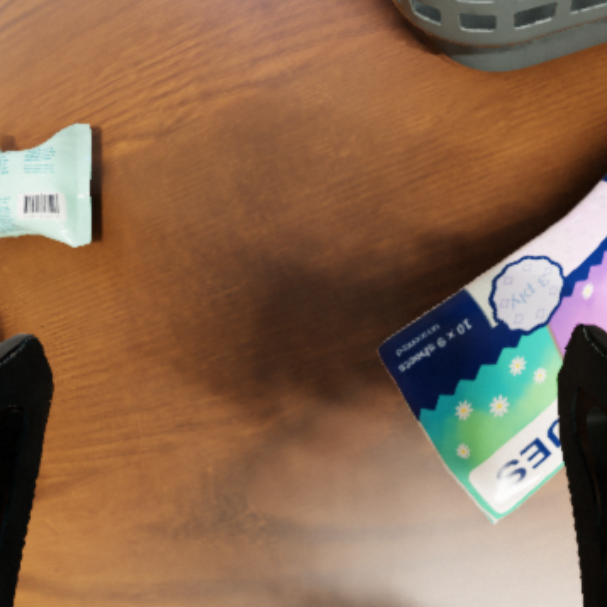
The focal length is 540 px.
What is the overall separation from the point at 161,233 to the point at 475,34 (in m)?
0.198

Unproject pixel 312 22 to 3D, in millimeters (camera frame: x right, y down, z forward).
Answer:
(6, -176, 307)

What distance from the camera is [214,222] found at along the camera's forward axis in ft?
0.943

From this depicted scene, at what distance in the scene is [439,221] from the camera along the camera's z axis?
0.253 m

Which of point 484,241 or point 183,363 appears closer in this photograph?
point 484,241

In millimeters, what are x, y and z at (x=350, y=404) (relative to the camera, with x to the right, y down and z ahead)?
(21, 46, 243)

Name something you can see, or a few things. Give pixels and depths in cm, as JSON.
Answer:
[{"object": "multicolour tissue pack", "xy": [497, 387], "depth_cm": 16.9}]

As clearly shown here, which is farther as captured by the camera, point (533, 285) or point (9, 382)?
point (533, 285)

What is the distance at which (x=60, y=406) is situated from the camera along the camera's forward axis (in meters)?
0.285

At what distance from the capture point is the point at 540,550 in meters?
0.203

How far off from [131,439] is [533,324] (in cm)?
20.4

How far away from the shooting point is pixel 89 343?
0.291m

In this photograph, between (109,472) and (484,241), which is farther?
(109,472)

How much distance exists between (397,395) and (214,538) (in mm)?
111

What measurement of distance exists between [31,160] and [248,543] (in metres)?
0.243

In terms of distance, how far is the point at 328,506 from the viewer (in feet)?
0.767

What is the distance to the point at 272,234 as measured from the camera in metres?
0.276

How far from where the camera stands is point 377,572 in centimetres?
22.0
